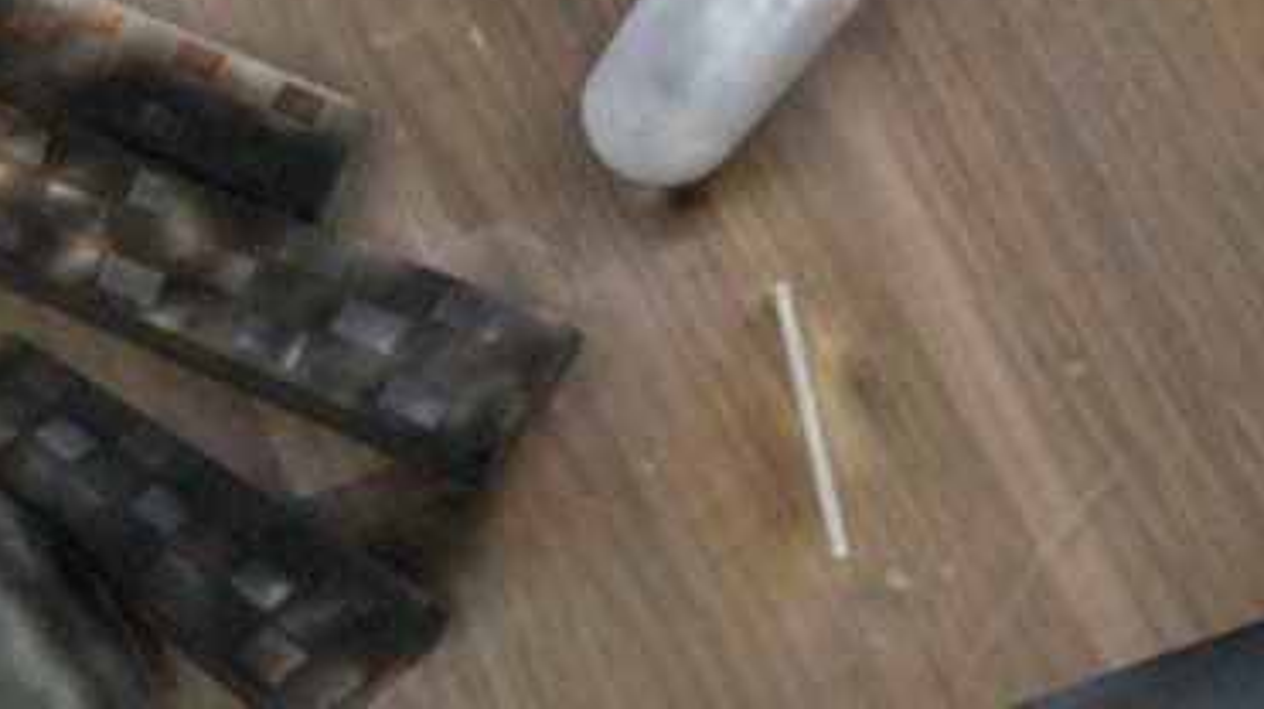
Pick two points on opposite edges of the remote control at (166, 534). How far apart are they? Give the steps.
Physical size ≈ 4.0 cm
Edges: (123, 603), (214, 460)
Size in pixels = √((214 − 123)² + (603 − 460)²) = 169 px
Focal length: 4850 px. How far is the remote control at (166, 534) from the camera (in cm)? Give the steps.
Distance from the camera = focal length × physical size ÷ size in pixels = 4850 × 4.0 ÷ 169 = 114.8 cm
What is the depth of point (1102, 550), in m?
1.145
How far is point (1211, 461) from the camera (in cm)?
115.6
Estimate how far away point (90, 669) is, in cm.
111.0
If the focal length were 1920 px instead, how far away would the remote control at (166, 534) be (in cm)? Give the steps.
Distance from the camera = focal length × physical size ÷ size in pixels = 1920 × 4.0 ÷ 169 = 45.4 cm
